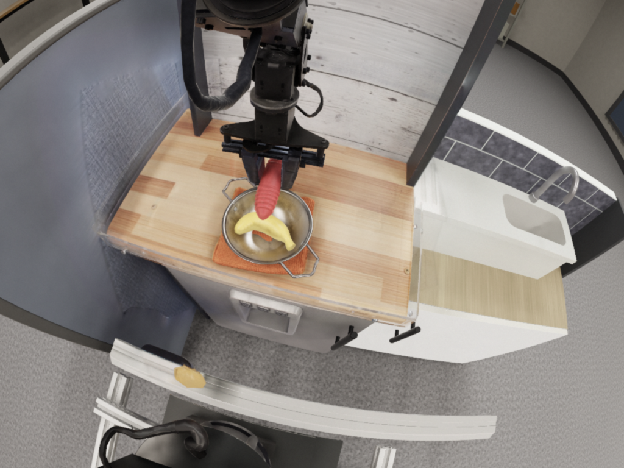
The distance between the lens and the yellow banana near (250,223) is 31.3 centimeters.
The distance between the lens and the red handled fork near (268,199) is 28.0 centimeters.
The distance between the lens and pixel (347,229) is 36.1 centimeters.
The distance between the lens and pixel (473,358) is 73.8 centimeters.
